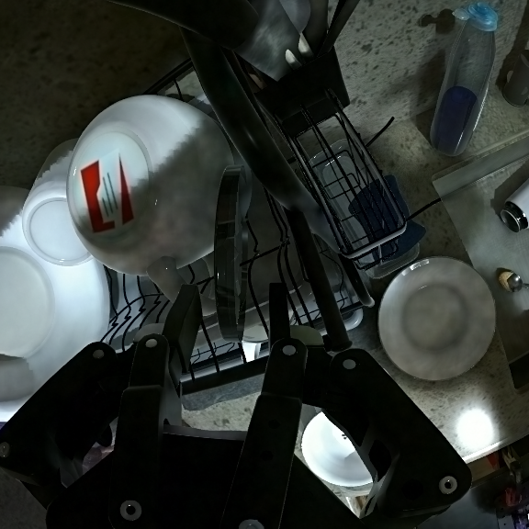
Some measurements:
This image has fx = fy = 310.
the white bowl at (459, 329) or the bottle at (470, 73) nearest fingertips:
The bottle.
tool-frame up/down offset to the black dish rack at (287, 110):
Up: 7.8 centimeters.
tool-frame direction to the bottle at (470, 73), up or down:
Up.
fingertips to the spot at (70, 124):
26.2 centimeters.
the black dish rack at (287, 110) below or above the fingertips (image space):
Above.
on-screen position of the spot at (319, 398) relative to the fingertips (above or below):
Below.
